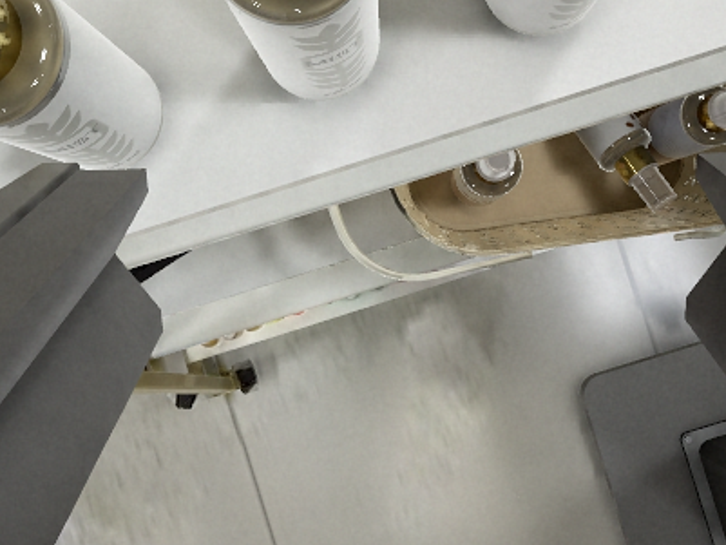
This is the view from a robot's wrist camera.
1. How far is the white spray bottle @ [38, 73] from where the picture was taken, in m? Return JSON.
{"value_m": 0.245}
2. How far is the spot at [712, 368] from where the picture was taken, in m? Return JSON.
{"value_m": 1.453}
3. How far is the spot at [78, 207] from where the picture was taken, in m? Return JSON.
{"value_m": 0.097}
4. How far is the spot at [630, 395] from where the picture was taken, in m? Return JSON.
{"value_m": 1.456}
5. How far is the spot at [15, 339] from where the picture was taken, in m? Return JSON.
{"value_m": 0.071}
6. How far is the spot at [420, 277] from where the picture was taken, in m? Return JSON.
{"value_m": 0.656}
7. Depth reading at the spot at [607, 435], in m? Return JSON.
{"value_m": 1.457}
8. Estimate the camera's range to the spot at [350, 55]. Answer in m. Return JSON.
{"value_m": 0.303}
